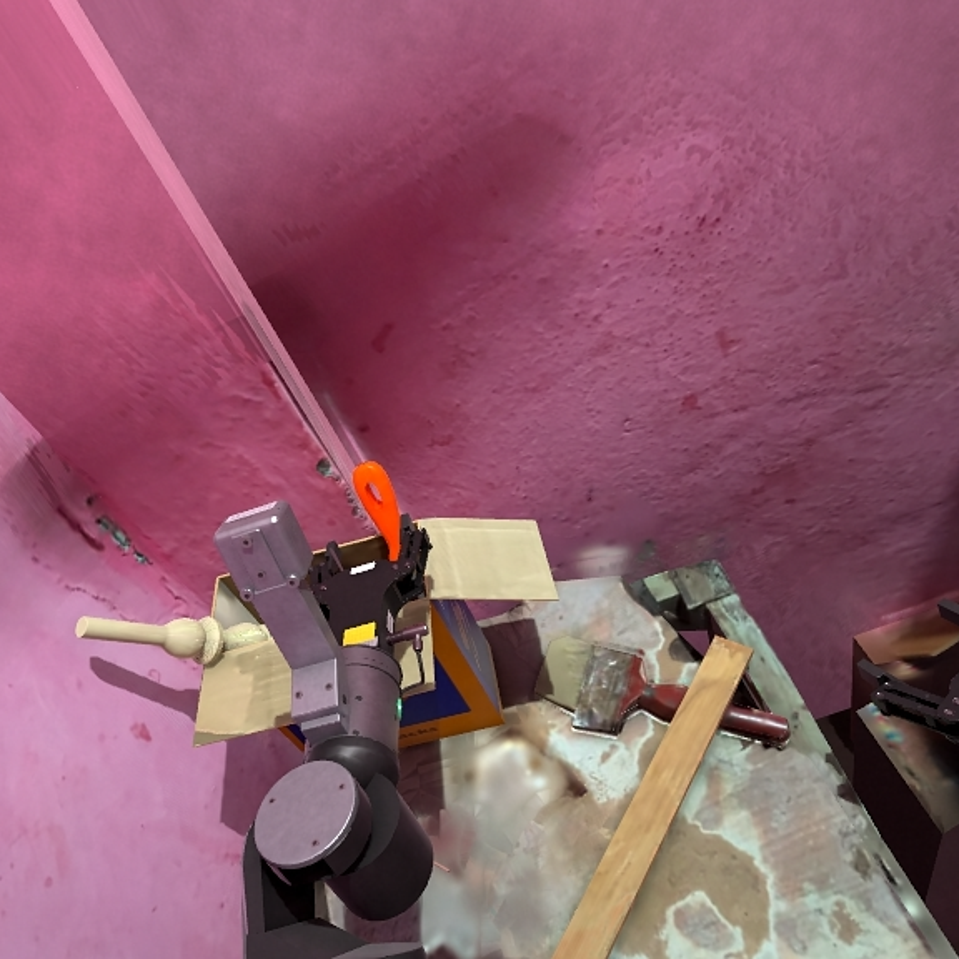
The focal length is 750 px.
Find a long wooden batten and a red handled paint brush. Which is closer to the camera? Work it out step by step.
Long wooden batten: at (625, 874), depth: about 63.5 cm
Red handled paint brush: at (608, 683), depth: about 76.1 cm
Compare the depths: 63.5 < 76.1
Closer: long wooden batten
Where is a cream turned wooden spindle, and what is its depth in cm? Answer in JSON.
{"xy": [185, 631], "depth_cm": 64.9}
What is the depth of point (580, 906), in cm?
63.2
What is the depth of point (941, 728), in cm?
50.3
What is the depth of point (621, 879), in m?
0.633
